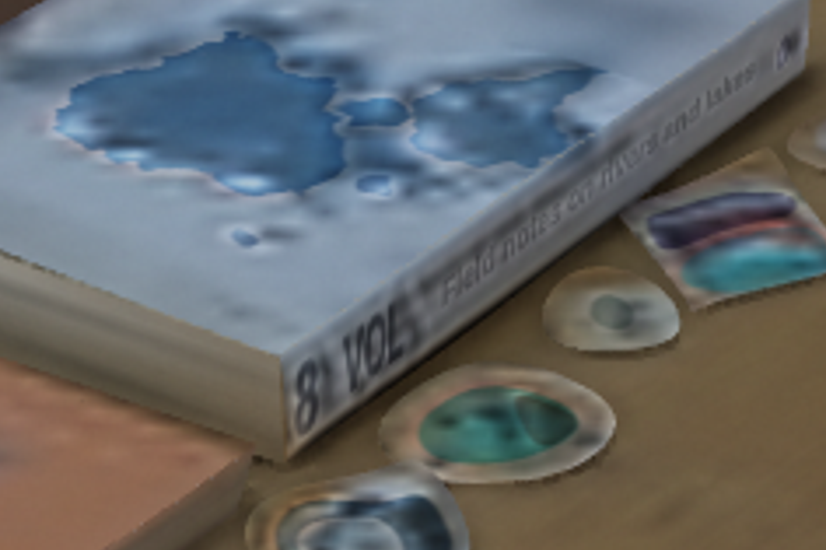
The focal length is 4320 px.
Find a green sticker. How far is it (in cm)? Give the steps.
Position in the image: (442, 422)
Opposite edges: (381, 422), (616, 422)
Span in pixels = 616 - 381 = 235 px
True span ~ 6.5 cm
Distance from the camera = focal length * true span / span in pixels = 4320 * 6.5 / 235 = 119.5 cm
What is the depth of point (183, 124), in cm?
130.8
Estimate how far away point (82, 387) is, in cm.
120.4
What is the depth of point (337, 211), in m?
1.25
